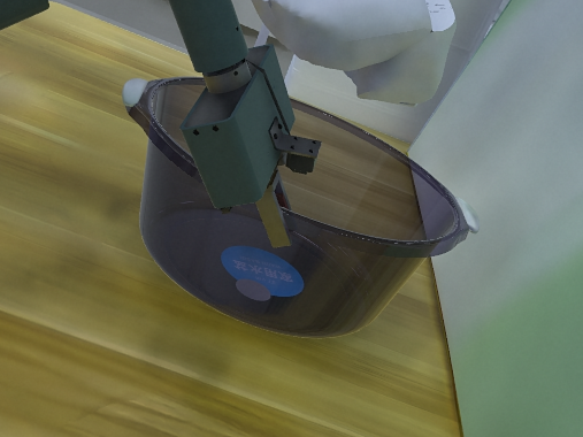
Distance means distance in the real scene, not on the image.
Work out how far pixel [325, 54] is from pixel [490, 328].
Estimated: 0.342 m.

Does pixel [476, 143] sit beyond the 2 m mark from the camera?
No

Depth of pixel [138, 98] from the viewer?
Roughly 0.884 m from the viewpoint.

